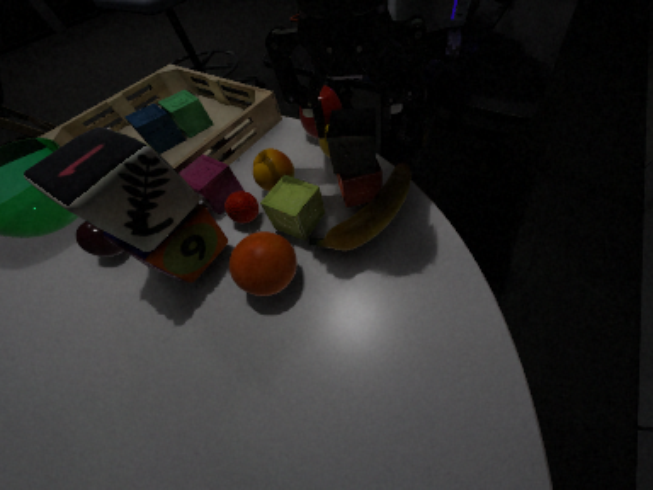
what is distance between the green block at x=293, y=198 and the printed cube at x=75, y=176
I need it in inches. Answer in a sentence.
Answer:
Between the green block at x=293, y=198 and the printed cube at x=75, y=176, the distance is 7.2 inches.
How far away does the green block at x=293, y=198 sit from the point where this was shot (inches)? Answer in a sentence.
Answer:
The image puts the green block at x=293, y=198 at a depth of 12.6 inches.
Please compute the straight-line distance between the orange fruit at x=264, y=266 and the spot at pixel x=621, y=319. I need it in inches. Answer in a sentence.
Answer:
The segment joining the orange fruit at x=264, y=266 and the spot at pixel x=621, y=319 has a length of 51.1 inches.
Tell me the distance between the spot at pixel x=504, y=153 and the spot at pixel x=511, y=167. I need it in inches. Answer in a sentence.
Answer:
The spot at pixel x=504, y=153 and the spot at pixel x=511, y=167 sit about 4.4 inches from each other.
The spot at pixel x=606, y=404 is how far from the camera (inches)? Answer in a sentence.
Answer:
The z-distance from the camera to the spot at pixel x=606, y=404 is 27.8 inches.
